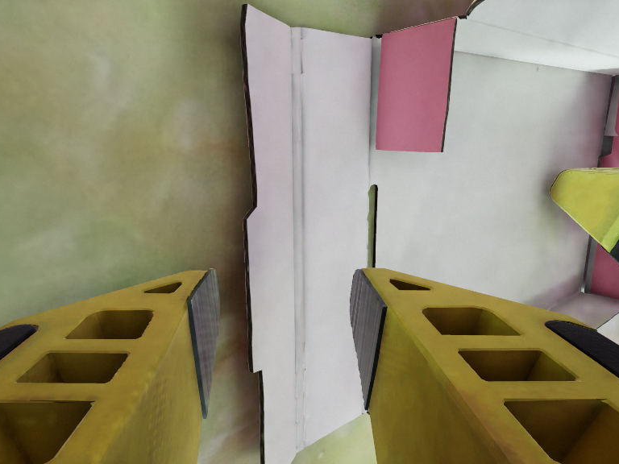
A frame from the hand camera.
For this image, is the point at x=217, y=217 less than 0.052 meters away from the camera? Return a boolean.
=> False
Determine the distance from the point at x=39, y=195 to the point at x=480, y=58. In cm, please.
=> 15.8 centimeters
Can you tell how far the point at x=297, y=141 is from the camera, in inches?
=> 4.6 inches
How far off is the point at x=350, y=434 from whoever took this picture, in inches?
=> 6.3 inches
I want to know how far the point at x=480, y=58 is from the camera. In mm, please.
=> 170 millimeters
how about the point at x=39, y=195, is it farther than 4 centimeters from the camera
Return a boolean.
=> True
